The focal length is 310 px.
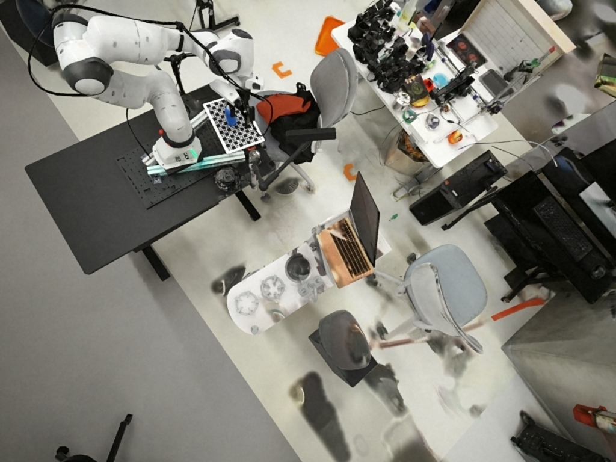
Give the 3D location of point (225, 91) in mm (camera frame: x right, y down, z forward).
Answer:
(-301, -508, 1124)

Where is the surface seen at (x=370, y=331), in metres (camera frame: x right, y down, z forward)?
(0.453, 0.729, 2.252)

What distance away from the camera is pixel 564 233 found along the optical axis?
185.7 centimetres

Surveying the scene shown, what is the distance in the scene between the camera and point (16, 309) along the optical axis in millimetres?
1950

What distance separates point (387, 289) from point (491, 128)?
1.32 metres

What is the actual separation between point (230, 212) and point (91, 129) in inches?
47.72

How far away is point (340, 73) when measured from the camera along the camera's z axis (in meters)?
1.66

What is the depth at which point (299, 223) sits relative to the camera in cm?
237.3

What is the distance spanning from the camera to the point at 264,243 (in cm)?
229.3

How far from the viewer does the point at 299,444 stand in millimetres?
2002

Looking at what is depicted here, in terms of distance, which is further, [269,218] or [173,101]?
[269,218]

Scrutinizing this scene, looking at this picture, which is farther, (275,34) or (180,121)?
(275,34)

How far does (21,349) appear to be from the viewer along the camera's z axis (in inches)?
74.89

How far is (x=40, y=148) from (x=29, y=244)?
70.2 centimetres

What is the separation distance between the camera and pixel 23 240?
6.739ft

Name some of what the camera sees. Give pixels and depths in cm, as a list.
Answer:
- office chair (450,296): 190.4 cm
- laptop (337,239): 149.3 cm
- computer (461,189): 208.2 cm
- grey chair (332,71): 170.9 cm

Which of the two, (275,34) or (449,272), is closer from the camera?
(449,272)

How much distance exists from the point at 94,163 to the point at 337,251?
4.082 feet
